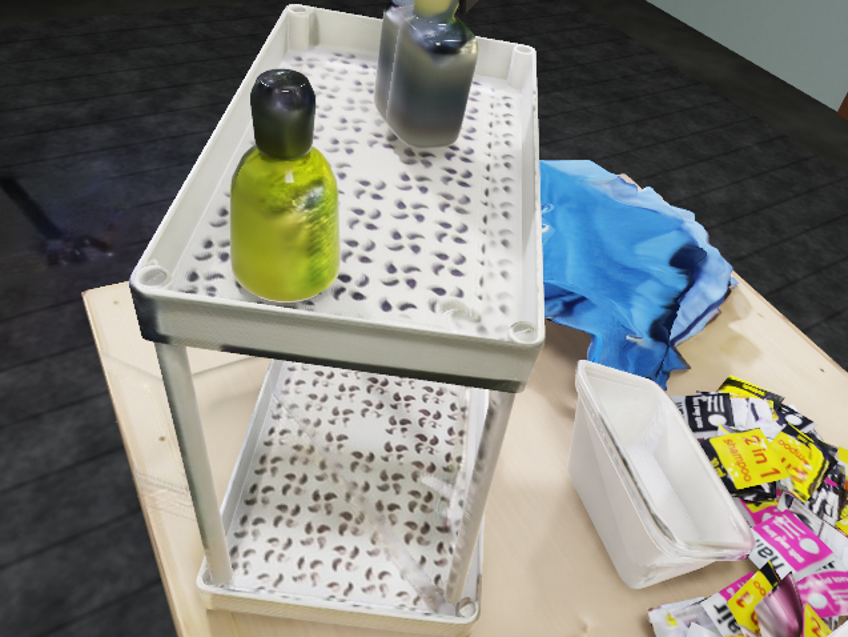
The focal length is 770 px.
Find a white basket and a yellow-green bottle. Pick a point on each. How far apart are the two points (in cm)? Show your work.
White basket: pixel (671, 479), depth ≈ 58.6 cm
Yellow-green bottle: pixel (301, 221), depth ≈ 31.5 cm
Difference in the image plane ≈ 28.6 cm
Depth difference = 58.6 - 31.5 = 27.1 cm
Straight-line distance = √(difference in the image plane² + depth difference²) = √(28.6² + 27.1²) = 39.4 cm
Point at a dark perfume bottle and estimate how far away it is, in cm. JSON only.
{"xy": [445, 69], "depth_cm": 40.4}
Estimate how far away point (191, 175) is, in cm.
35.9
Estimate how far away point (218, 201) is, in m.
0.389
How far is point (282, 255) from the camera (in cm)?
32.1
